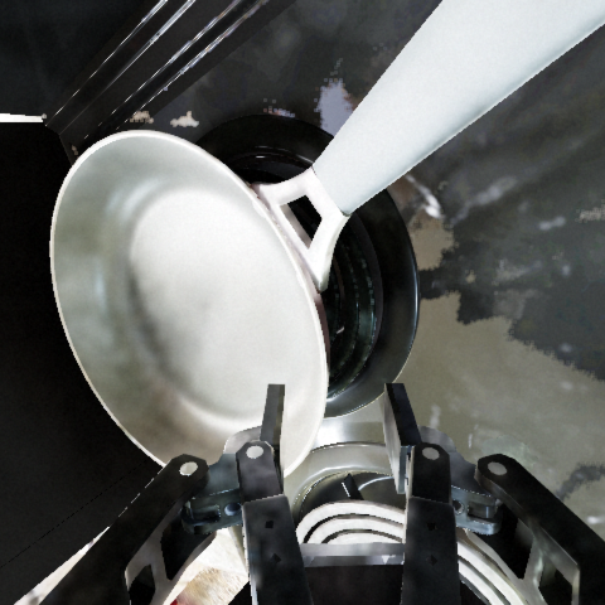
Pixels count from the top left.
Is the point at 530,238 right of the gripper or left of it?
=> Right
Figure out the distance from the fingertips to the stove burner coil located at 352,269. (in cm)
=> ~7.0 cm
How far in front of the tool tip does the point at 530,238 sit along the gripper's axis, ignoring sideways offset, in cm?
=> ~3.0 cm
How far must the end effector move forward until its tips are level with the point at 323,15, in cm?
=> ~8.3 cm
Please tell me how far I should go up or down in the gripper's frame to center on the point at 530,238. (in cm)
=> Up by 6.2 cm
